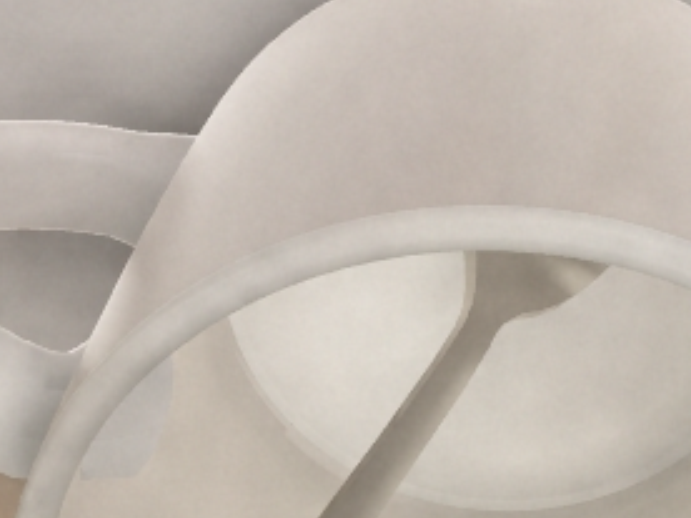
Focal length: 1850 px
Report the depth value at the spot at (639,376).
Around 24.8 centimetres.

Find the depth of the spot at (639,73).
Roughly 18.7 centimetres.

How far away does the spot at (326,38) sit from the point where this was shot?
Close to 20.7 centimetres.

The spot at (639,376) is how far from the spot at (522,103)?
My estimate is 8.3 centimetres.

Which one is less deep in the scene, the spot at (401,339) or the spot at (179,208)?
That's the spot at (179,208).

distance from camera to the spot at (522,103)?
Maybe 17.4 centimetres.

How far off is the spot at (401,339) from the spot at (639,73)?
It comes to 7.2 centimetres.

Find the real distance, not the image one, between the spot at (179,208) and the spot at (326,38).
Somewhere around 3.3 centimetres.

